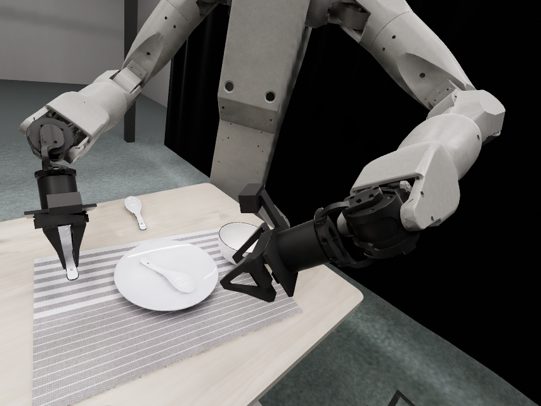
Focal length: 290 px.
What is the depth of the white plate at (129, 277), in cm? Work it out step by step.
Actual size ≈ 20.0 cm
Edges: (114, 275), (218, 275)
Apparent size = 218 - 114 = 104 px
Depth = focal length * actual size / apparent size = 290 * 20.0 / 104 = 55.8 cm
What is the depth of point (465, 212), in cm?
98.3
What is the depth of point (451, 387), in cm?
119.5
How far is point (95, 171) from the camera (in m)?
2.23
